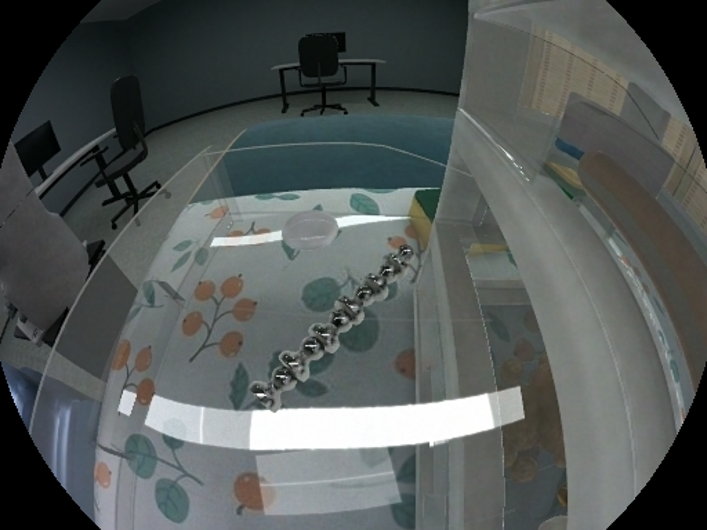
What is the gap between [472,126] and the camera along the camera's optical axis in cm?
7.3

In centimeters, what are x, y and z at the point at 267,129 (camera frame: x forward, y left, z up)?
(48.0, 19.1, 30.1)

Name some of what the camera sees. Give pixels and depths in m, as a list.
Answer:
- whitish rounded disc [305,236]: 0.107 m

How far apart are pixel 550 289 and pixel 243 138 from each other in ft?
1.834

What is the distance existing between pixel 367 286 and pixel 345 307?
0.039ft

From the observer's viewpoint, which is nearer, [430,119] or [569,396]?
[569,396]

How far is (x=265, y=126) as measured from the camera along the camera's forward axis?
1.629ft

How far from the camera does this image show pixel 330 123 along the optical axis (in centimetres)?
47.9

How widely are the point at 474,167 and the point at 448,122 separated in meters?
0.574

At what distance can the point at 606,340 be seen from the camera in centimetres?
2.1

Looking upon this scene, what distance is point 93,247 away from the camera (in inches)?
9.00

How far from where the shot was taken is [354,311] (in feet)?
0.266

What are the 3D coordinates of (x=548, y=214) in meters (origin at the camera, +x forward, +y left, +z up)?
(0.038, -0.038, 0.010)

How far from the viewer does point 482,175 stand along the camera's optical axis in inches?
2.67

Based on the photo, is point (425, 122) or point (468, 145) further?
point (425, 122)

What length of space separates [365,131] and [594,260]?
1.574 ft

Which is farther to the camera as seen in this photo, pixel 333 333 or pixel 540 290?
pixel 333 333

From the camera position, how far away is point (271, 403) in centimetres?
6.1
